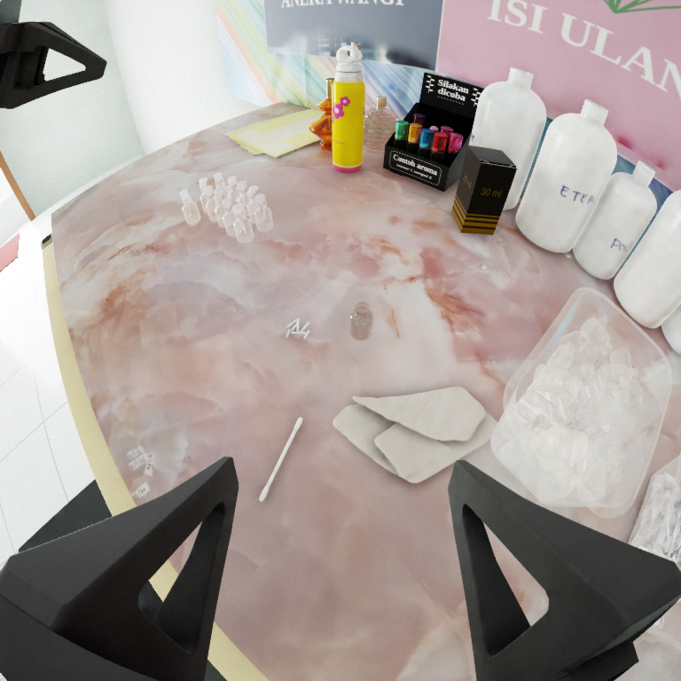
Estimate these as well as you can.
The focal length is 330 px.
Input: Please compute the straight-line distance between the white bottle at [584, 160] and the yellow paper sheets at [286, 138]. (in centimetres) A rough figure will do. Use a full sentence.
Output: Measured point to point, the white bottle at [584, 160] and the yellow paper sheets at [286, 138] are 50cm apart.
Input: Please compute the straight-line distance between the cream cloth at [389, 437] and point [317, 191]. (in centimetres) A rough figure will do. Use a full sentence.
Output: Measured point to point, the cream cloth at [389, 437] and point [317, 191] are 36cm apart.
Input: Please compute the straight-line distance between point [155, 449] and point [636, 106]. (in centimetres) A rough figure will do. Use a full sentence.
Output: Measured point to point, point [155, 449] and point [636, 106] are 64cm apart.
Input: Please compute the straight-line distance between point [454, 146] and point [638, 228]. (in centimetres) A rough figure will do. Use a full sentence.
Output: Measured point to point, point [454, 146] and point [638, 228] are 28cm apart.
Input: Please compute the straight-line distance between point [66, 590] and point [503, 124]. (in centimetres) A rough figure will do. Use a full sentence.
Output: Measured point to point, point [66, 590] and point [503, 124] are 49cm apart.
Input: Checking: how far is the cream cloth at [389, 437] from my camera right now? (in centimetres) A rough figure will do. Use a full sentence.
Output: The camera depth at the cream cloth at [389, 437] is 24cm.
